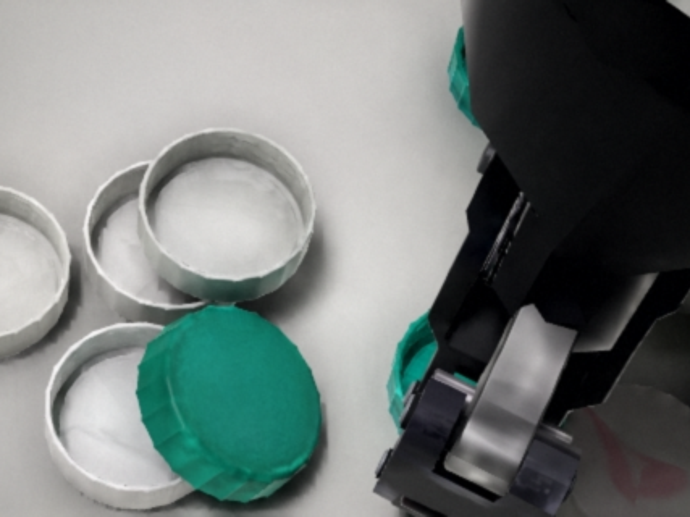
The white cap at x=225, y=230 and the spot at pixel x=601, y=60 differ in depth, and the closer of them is the spot at pixel x=601, y=60.
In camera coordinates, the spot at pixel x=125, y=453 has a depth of 12.8 in.
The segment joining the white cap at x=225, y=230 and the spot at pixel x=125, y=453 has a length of 2.2 in.
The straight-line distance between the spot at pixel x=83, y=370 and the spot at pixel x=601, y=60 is 6.9 in.
